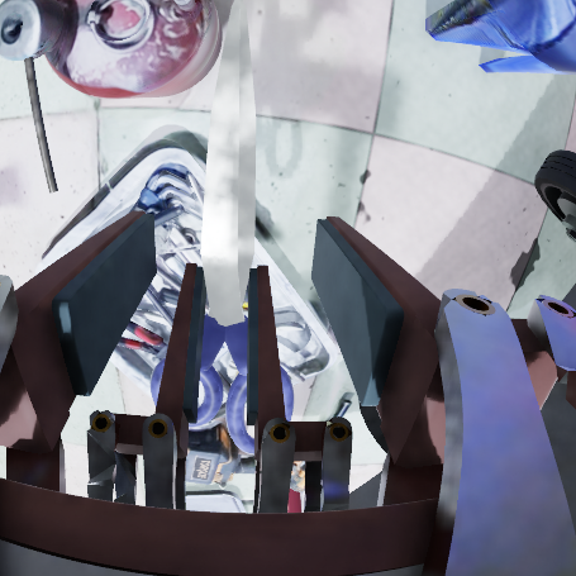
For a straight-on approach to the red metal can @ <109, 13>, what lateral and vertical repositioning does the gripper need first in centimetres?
Left 7.2 cm, then up 11.2 cm
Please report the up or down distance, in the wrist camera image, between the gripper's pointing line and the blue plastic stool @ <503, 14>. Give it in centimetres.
Up 14.5 cm
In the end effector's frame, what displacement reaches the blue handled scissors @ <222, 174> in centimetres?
Left 0.5 cm, then up 1.9 cm, then forward 2.5 cm
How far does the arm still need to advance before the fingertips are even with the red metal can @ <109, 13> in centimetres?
9.7 cm
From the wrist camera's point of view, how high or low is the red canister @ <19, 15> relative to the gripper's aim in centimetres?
Up 11.6 cm
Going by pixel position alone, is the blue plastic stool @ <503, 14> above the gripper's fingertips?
Yes
